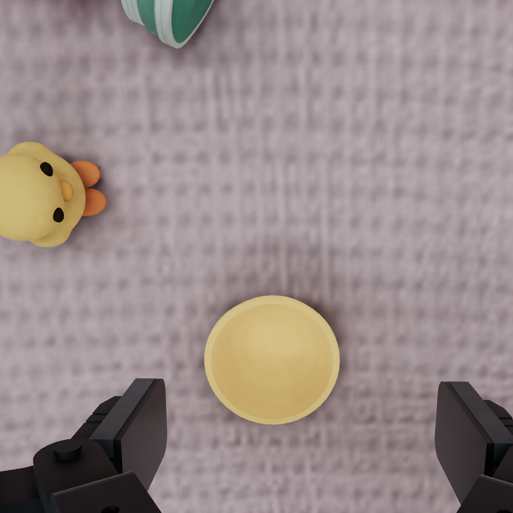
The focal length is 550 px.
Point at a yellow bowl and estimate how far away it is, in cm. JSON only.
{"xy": [283, 377], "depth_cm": 21.9}
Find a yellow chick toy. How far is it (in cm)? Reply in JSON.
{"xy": [36, 193], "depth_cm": 16.8}
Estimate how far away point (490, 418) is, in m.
0.123
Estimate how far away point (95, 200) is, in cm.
20.0
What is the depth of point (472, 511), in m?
0.079
